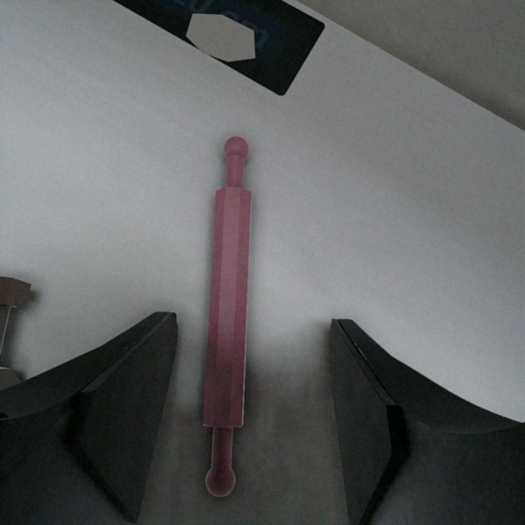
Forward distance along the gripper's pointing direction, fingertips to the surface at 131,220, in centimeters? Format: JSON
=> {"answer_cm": 3.7}
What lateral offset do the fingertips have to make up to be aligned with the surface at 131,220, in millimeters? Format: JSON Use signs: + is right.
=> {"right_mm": -44}
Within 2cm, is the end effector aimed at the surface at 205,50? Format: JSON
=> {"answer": false}
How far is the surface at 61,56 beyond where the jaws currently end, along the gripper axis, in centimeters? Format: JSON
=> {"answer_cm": 9.4}
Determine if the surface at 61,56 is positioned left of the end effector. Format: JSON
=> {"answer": true}
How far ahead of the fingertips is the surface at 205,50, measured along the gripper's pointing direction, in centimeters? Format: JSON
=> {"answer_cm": 9.6}
